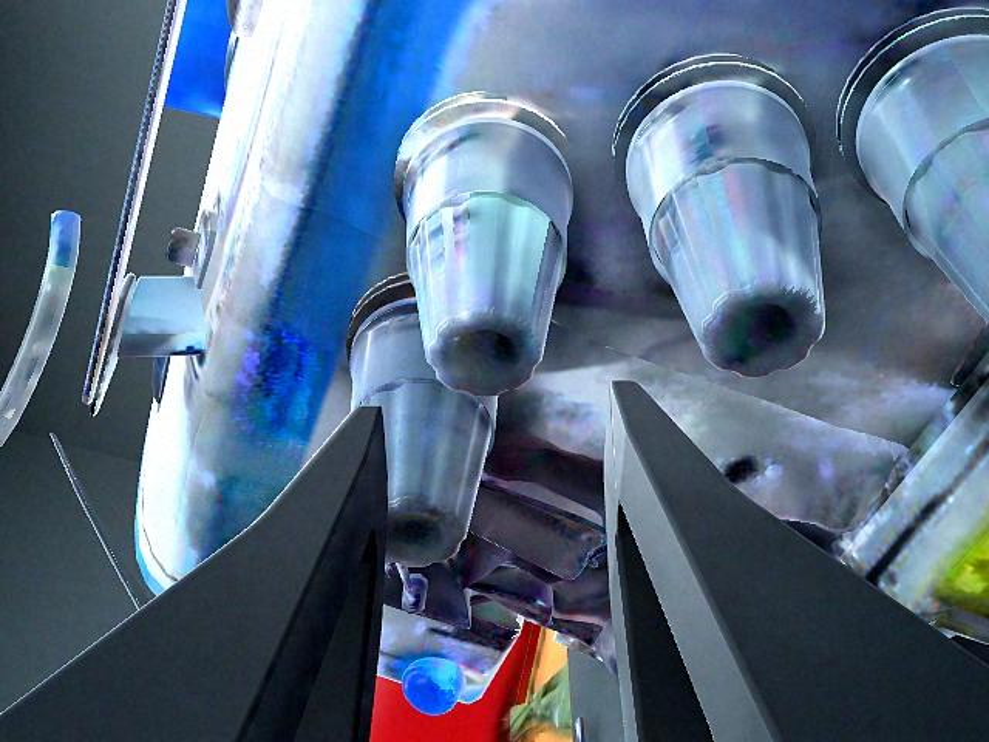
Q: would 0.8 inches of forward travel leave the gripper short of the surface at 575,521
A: Yep
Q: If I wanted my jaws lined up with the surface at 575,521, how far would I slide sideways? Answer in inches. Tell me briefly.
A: 0.6 inches to the right.
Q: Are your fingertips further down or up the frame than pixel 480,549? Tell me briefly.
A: The fingertips are further up in the frame.
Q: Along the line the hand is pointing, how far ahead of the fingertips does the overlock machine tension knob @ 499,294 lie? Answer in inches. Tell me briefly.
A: Around 0.6 inches forward.
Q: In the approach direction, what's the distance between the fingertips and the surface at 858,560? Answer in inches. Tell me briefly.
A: 1.6 inches from the fingertips.
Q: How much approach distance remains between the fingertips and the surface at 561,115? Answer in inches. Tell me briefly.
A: 2.2 inches forward.
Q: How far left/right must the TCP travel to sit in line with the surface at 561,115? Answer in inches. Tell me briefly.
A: Looks like 0.4 inches to the right.
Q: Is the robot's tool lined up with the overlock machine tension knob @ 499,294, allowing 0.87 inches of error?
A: Yep
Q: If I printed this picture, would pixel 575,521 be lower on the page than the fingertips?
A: Yep.
